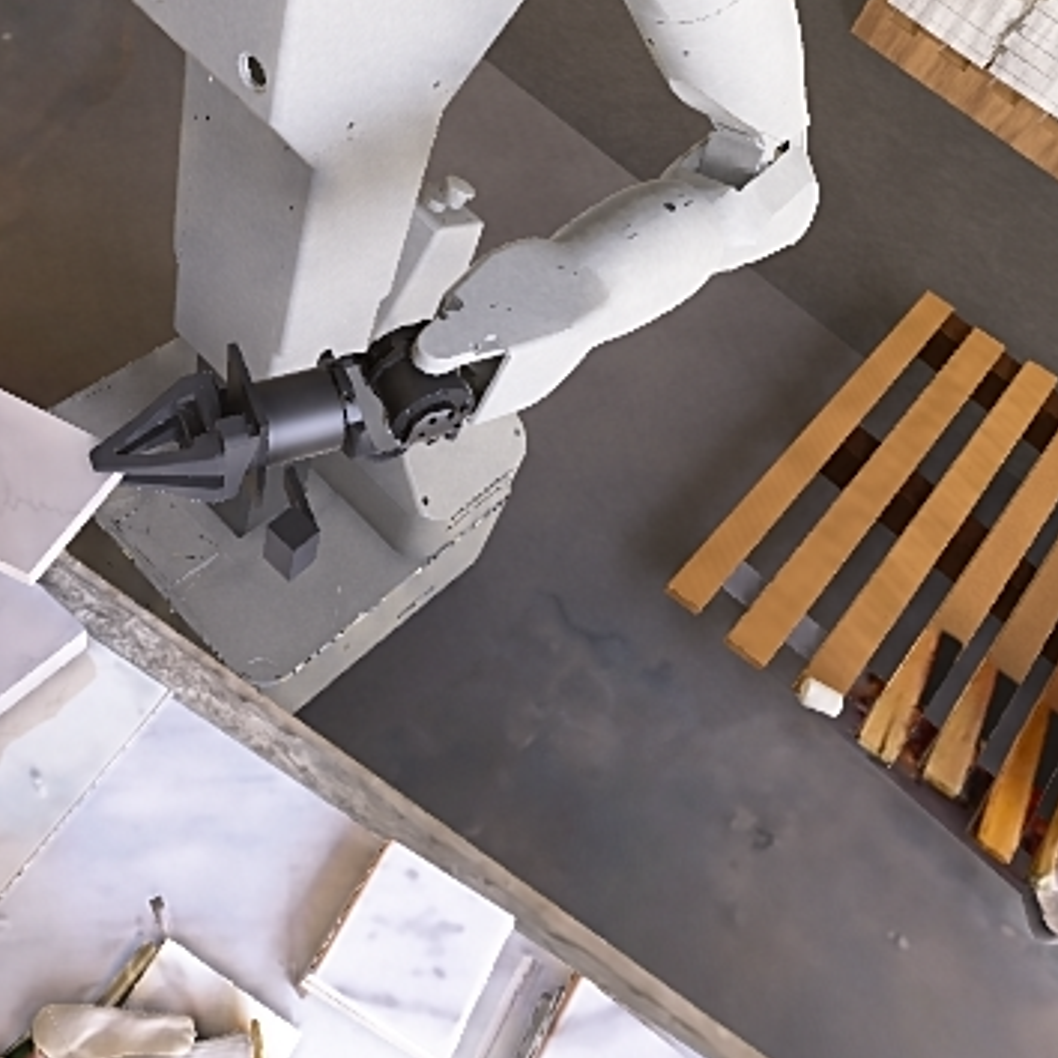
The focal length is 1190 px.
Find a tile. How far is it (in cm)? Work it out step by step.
Pixel: (422, 939)
Edges: (347, 911), (480, 991)
Apparent size = sqrt((480 - 347)^2 + (991 - 911)^2) = 155 px
Actual size: about 10.0 cm
Distance = focal length * actual size / apparent size = 1190 * 10.0 / 155 = 76.8 cm
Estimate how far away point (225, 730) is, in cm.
86.2
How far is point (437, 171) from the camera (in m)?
2.45
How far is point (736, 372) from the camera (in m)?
2.34
